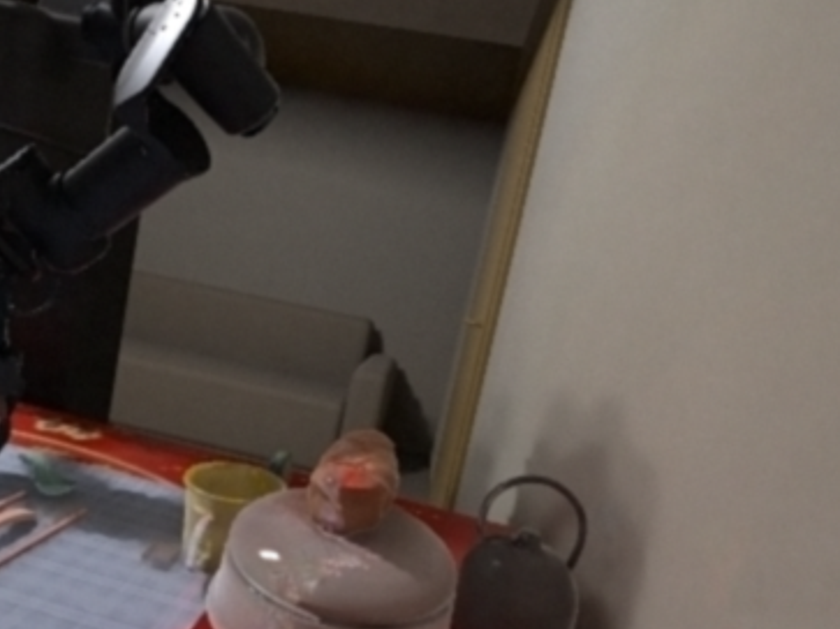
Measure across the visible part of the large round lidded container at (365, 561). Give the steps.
Real span ~ 18.3 cm
Endpoints: (229, 536), (455, 579)
Span in the image = sqrt((455 - 229)**2 + (579 - 536)**2) = 230 px
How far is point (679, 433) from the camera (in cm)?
45.4
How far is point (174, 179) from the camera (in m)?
0.574
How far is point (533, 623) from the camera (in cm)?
49.7
